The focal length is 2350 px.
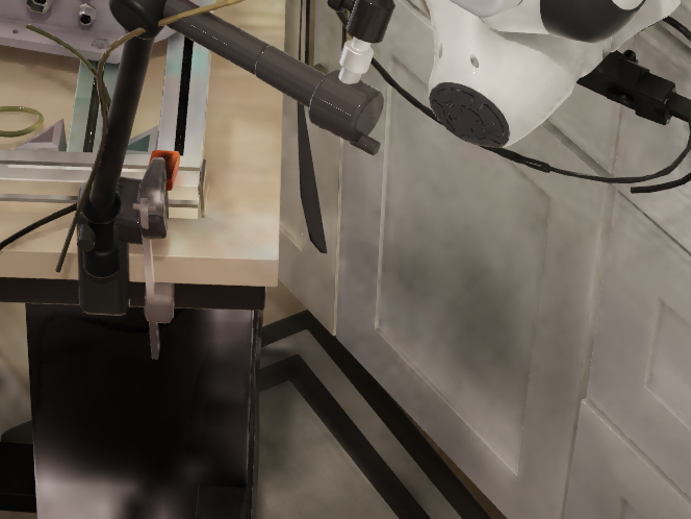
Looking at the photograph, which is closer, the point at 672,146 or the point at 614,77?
the point at 614,77

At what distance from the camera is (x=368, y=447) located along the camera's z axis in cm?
278.1

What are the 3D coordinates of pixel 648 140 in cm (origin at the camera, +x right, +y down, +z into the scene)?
(26.4, -10.4, 204.6)

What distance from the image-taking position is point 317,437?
109.87 inches

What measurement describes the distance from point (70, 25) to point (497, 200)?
19.13 inches

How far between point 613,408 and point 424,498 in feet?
1.629

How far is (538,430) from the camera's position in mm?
2426

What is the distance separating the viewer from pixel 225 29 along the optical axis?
1.529 metres

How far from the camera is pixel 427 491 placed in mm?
2734

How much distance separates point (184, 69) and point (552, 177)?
1.231ft

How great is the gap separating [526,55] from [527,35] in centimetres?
1.8

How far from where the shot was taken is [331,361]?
113.53 inches

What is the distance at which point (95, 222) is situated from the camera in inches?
74.78

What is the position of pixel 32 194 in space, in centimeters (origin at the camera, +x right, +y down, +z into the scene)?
(-26.3, -5.5, 197.2)

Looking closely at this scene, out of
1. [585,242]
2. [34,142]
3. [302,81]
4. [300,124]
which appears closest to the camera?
[302,81]

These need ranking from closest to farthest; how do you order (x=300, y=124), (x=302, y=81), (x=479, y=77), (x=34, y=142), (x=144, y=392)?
1. (x=302, y=81)
2. (x=479, y=77)
3. (x=300, y=124)
4. (x=34, y=142)
5. (x=144, y=392)

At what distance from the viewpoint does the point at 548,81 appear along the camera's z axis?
1.751 meters

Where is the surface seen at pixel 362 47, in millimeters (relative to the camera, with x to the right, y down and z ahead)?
(11, -134, 1483)

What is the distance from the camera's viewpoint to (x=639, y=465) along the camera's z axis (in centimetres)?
226.6

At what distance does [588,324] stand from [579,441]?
0.476 feet

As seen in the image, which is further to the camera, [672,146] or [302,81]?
[672,146]

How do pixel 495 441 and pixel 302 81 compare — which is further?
pixel 495 441

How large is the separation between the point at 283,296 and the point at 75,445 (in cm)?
55.3
